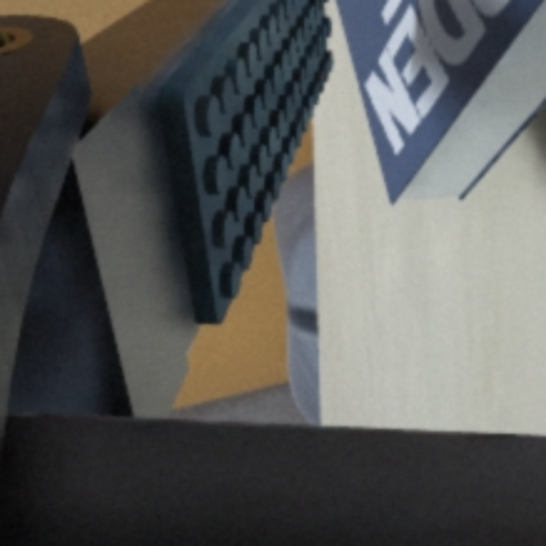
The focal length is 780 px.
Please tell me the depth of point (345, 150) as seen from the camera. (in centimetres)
About 24.8 cm from the camera.

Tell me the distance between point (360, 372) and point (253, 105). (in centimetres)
21.0 cm or so.

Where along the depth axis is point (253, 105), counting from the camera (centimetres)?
7.2 cm or so.

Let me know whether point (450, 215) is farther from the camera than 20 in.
No.

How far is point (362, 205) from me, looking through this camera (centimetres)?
Point (362, 205) sits about 24.4 cm away.

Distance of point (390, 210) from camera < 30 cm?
Yes.

